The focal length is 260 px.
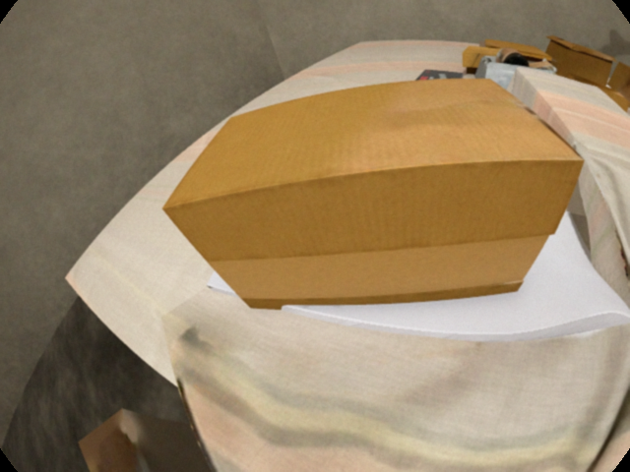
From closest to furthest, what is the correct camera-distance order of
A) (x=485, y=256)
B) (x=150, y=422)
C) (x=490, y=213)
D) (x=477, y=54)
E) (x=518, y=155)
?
1. (x=518, y=155)
2. (x=490, y=213)
3. (x=485, y=256)
4. (x=150, y=422)
5. (x=477, y=54)

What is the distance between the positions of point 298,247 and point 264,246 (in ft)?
0.06

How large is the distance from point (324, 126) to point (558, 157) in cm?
12.1

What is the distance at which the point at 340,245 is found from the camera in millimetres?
134

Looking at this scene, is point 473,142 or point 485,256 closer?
point 473,142

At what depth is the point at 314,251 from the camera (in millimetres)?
140

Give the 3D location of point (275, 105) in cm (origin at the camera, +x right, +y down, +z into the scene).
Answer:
(-3.1, -10.2, 18.7)

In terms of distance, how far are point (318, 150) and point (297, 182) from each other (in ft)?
0.08

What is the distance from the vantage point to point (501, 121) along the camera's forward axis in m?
0.10

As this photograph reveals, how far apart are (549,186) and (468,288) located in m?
0.09

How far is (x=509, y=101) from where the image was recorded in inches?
4.49

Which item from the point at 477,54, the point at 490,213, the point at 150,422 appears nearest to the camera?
the point at 490,213

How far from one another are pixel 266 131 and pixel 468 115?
0.389ft

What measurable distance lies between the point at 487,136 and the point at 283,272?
0.14 meters

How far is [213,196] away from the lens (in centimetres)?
11.8

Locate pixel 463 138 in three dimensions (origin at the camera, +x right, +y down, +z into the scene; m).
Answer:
(0.066, -0.044, 0.098)

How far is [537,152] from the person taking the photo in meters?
0.08

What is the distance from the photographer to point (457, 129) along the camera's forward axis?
0.10 meters

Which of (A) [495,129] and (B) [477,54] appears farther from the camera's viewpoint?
(B) [477,54]

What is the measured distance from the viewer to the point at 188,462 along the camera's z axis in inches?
11.08

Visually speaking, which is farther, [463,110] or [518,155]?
[463,110]

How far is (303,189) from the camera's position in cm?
10.8

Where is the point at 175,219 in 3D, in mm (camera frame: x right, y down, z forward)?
(-78, -9, 133)
